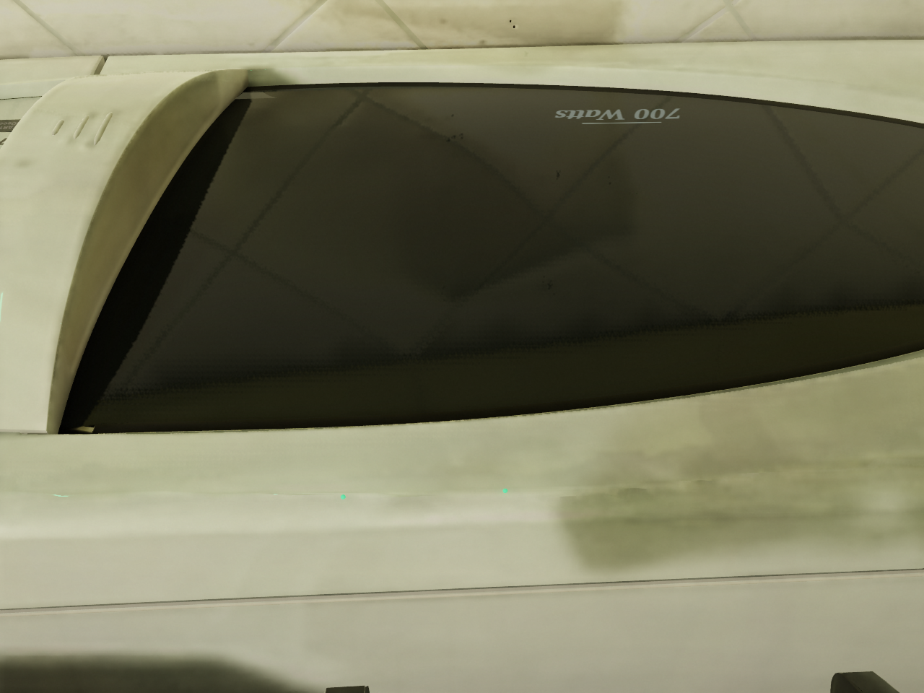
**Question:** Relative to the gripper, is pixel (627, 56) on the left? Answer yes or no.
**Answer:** no

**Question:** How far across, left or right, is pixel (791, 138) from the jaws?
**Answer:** right 105 millimetres

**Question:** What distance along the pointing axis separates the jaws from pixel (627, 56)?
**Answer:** 236 millimetres

